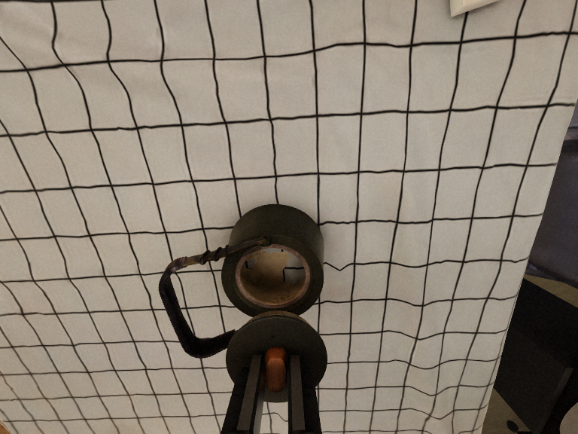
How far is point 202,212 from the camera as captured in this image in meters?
0.197

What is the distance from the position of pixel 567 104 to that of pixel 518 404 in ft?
1.473

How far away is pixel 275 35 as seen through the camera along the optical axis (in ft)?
0.510

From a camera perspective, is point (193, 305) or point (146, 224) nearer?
point (146, 224)

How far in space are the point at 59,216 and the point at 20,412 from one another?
33.6 cm

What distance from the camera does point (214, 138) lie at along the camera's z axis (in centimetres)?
17.7

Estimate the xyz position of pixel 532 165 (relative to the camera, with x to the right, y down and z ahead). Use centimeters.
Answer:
(21.6, -4.6, 18.2)

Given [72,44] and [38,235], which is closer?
[72,44]

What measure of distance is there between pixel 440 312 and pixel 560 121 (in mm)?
203

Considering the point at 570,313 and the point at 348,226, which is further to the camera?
the point at 570,313

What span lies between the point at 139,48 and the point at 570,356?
60.3cm

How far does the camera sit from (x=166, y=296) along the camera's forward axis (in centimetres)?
13.4

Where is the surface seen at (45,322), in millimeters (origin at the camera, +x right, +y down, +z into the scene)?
(-287, 124, 242)

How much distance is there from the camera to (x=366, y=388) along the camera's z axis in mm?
275

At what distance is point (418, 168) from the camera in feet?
0.594

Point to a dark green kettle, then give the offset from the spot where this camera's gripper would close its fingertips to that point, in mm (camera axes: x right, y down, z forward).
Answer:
(269,227), offset (-8, -81, 44)

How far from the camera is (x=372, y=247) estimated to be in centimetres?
21.0

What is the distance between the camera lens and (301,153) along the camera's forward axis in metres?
0.181
